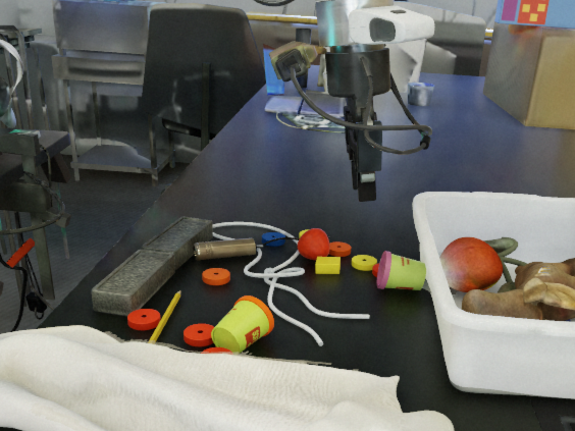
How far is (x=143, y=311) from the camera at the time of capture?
2.392ft

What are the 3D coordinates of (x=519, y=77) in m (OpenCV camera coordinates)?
(0.693, -0.407, 1.917)

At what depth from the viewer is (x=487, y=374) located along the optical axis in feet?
1.955

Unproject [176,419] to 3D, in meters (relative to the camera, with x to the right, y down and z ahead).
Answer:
(-0.093, 0.172, 0.528)

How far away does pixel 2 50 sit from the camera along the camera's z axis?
2129mm

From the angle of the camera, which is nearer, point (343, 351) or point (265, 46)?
point (343, 351)

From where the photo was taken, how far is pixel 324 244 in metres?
0.885

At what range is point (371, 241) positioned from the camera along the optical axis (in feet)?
3.198

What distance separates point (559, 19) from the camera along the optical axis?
5.882 feet

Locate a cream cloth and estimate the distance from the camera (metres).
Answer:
[251, 409], 0.531 metres

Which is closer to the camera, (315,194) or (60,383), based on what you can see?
(60,383)

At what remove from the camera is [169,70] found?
8.221 ft

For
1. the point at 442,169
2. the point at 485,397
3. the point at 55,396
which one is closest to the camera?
the point at 55,396

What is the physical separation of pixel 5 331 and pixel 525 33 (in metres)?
1.844

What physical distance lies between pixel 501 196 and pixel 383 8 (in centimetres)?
31.8

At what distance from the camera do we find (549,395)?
1.982ft

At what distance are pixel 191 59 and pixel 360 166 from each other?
187.1 cm

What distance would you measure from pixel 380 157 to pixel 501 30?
5.362ft
